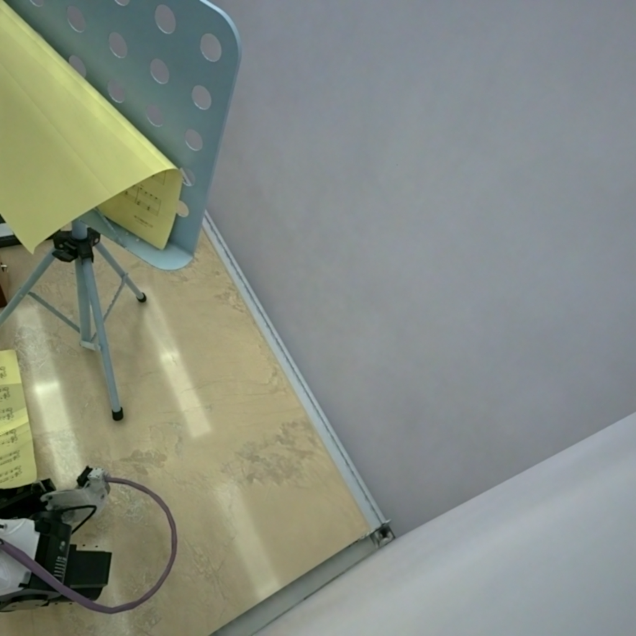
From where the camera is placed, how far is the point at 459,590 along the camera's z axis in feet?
0.68

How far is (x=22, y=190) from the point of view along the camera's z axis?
0.44 m

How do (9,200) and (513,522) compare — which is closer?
(513,522)

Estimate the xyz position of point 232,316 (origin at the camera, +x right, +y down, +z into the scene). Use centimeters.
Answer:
(-19.2, -0.3, 104.3)

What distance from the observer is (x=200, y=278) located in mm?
1078

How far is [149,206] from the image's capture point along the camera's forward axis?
510 mm

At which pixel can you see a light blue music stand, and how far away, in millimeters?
[90, 46], 416 millimeters

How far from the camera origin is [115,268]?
79.8 cm

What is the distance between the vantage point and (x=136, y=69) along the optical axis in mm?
412

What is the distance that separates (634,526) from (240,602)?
713mm

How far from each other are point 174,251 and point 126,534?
1.543 ft

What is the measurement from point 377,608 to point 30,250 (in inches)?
17.16

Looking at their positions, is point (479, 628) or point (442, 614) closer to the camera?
point (479, 628)

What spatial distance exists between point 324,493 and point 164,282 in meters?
0.57

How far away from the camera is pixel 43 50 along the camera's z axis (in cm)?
41.1

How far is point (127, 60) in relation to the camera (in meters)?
0.41

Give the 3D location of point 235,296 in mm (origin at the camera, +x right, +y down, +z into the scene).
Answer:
(-193, -50, 1080)

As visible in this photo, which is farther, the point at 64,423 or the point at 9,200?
the point at 64,423
